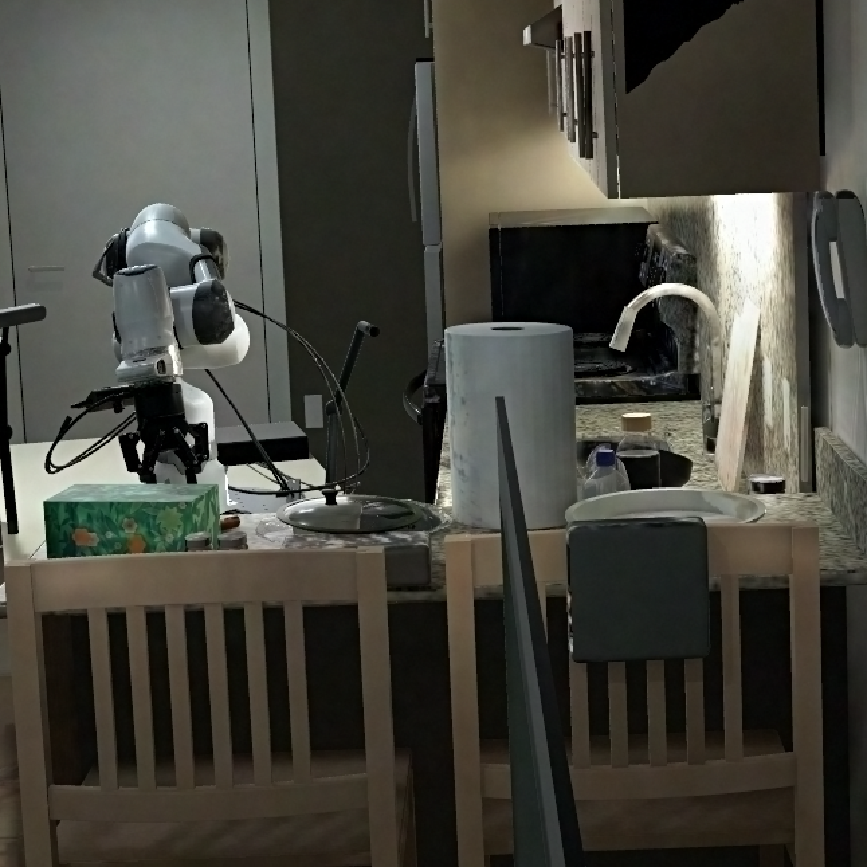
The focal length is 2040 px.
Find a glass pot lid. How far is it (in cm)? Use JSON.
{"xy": [361, 516], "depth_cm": 277.1}
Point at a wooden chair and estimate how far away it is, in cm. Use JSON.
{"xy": [769, 811], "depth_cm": 268.6}
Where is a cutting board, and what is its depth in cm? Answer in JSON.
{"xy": [746, 344], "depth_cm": 365.0}
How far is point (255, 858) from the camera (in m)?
2.606
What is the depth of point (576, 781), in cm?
255.5
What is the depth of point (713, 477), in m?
3.852
